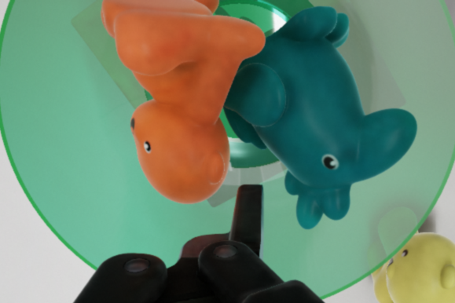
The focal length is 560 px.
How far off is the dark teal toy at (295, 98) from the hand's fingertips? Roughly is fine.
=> about 6 cm
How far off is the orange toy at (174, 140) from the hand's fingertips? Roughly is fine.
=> about 8 cm
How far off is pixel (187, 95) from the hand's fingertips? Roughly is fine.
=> about 8 cm
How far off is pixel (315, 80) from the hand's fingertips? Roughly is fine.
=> about 6 cm
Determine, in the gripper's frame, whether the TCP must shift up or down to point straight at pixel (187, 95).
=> up
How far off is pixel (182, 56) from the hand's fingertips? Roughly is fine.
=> about 8 cm
